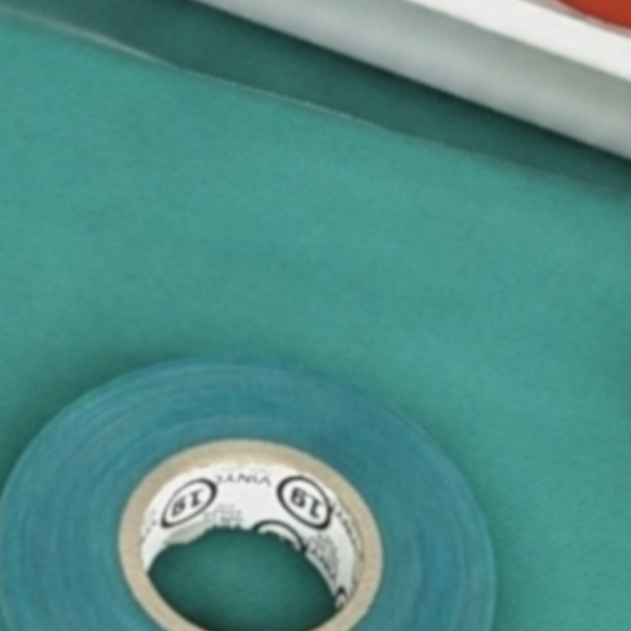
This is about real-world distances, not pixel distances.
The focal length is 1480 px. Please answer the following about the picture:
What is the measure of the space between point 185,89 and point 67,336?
74 millimetres

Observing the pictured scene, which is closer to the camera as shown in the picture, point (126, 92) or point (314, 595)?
point (314, 595)

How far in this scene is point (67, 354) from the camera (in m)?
0.259

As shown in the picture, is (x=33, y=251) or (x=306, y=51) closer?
(x=33, y=251)

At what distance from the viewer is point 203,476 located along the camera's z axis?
0.742 ft

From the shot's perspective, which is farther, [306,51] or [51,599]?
[306,51]

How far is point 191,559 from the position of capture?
0.235 meters

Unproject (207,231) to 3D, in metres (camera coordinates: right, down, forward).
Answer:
(-0.021, -0.016, 0.286)

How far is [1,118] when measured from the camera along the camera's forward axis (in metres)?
0.297

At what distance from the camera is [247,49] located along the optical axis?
0.349 metres

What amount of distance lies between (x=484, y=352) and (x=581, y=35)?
2.88 inches

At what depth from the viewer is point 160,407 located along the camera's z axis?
0.229m

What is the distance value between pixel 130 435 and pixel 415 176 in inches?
4.22

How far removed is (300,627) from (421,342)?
67mm

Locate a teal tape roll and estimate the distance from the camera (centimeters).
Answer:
[421,601], 21.3 centimeters

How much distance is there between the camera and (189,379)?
234 millimetres

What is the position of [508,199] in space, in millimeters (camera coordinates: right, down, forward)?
(40, -24, 308)

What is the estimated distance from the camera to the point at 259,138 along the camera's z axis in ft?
1.008
